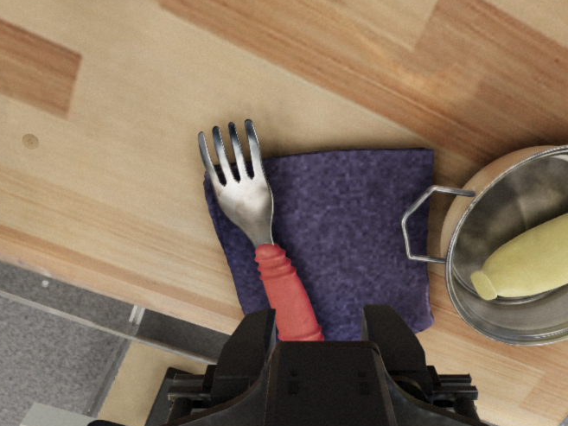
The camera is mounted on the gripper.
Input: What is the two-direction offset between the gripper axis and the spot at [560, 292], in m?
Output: 0.135 m to the right, 0.015 m down.
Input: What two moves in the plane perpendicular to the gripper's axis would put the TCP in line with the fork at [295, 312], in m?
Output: 0.010 m to the left, 0.014 m down.
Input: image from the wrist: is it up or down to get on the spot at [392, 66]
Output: Up.
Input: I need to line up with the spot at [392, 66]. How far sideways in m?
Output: 0.033 m to the right.
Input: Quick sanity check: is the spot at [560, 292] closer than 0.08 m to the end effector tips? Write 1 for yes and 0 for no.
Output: 0
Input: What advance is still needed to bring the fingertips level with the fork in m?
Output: 0.039 m.
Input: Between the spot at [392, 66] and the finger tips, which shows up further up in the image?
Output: The spot at [392, 66].
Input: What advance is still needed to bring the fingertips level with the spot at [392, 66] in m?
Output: 0.058 m.
